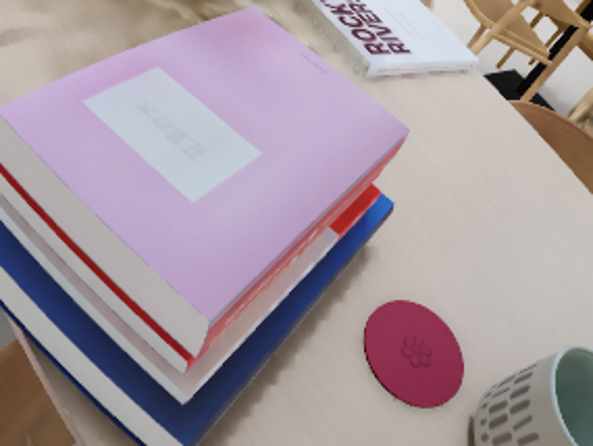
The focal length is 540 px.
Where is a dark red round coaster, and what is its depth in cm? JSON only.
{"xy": [406, 359], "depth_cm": 39.5}
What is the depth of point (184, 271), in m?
0.21
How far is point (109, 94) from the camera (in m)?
0.25
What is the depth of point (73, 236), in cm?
22.9
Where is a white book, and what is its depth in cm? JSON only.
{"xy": [369, 42], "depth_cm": 61.1}
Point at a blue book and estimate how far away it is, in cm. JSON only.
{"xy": [123, 407], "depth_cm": 26.2}
